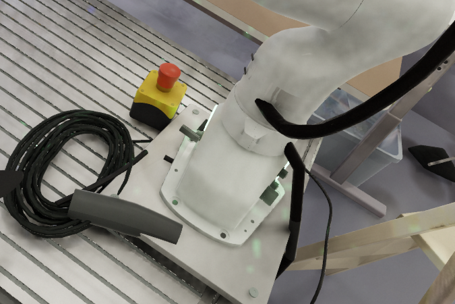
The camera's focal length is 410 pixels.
**the emergency stop button at (158, 113), width**
76 millimetres.

**How much does the emergency stop button at (158, 113) measure along its longest side?**
115 millimetres.

**How far into the scene is the emergency stop button at (158, 113), counting from the camera?**
700 millimetres.

